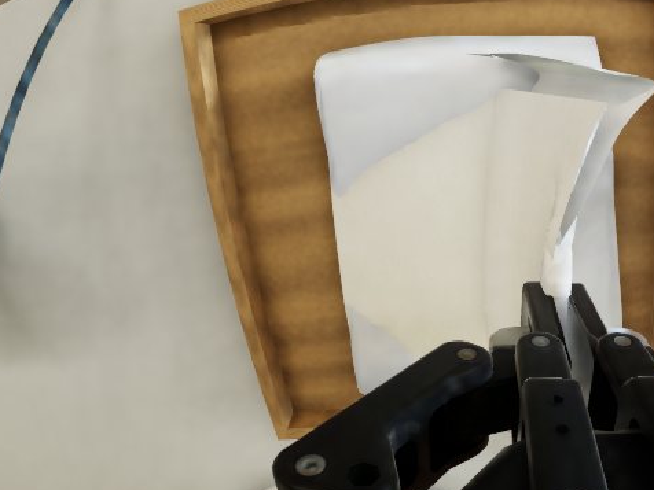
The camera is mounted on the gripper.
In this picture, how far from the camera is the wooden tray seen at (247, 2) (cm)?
22.6 cm.
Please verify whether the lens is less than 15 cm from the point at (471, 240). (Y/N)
N
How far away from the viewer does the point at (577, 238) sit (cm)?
Estimated at 24.3 cm.
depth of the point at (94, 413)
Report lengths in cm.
The depth is 35.9 cm.
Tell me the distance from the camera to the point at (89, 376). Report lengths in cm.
Around 34.8 cm.
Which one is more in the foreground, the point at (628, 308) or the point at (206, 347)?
The point at (628, 308) is nearer the lens.
